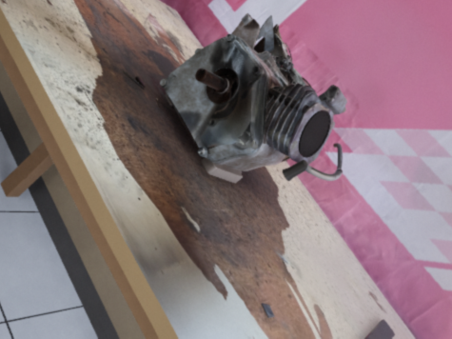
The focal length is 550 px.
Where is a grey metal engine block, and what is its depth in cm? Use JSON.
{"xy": [284, 138], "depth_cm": 76.8}
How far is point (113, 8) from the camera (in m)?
1.04
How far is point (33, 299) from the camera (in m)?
1.32
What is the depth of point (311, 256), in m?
0.94
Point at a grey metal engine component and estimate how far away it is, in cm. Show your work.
Location: (230, 121)
Edge pixels: (183, 125), (269, 76)
Span in pixels = sqrt((269 - 183)^2 + (125 - 76)^2) = 99 px
True span: about 14.7 cm
Distance from the camera = focal length * true span / span in pixels = 550 * 14.7 / 99 = 81.7 cm
